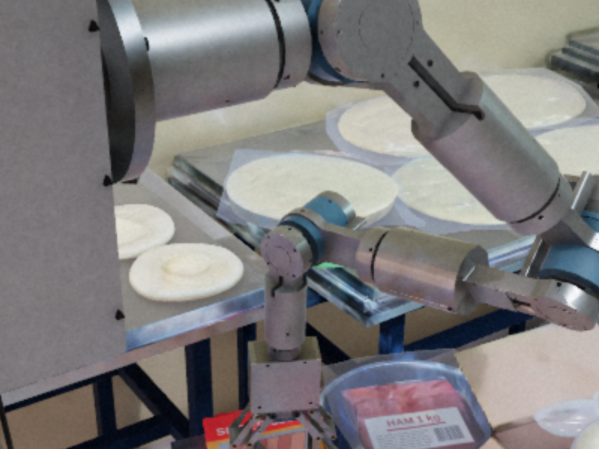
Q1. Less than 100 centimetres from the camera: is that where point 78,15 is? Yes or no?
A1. Yes

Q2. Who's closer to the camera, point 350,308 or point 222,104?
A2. Point 222,104, I think.

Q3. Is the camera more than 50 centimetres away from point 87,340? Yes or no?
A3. Yes

